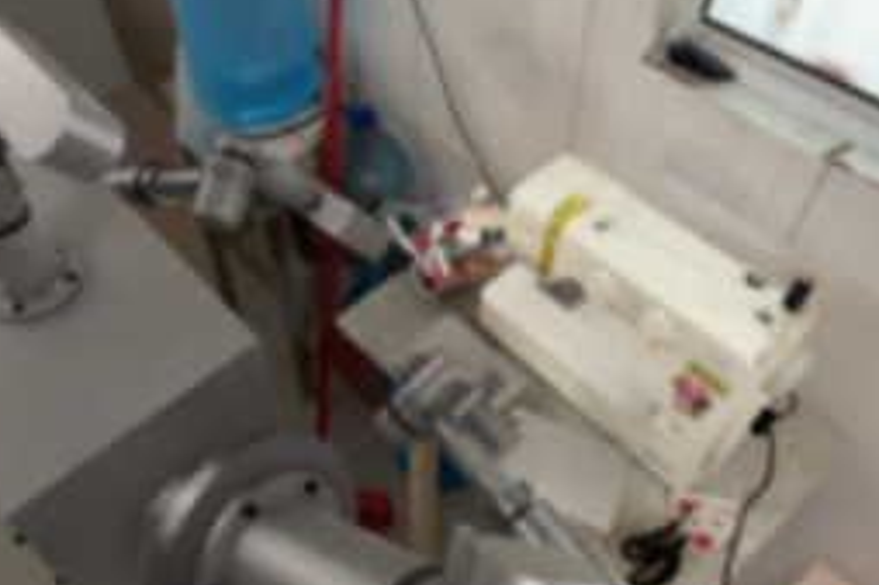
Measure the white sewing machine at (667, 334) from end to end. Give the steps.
Physical size ≈ 36.5 cm
Endpoints: (508, 209), (761, 409)
Size in pixels = √((761 − 508)² + (409 − 209)²) = 323 px
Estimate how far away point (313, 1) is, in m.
1.348
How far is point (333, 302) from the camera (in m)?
1.620
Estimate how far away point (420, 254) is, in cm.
123.9
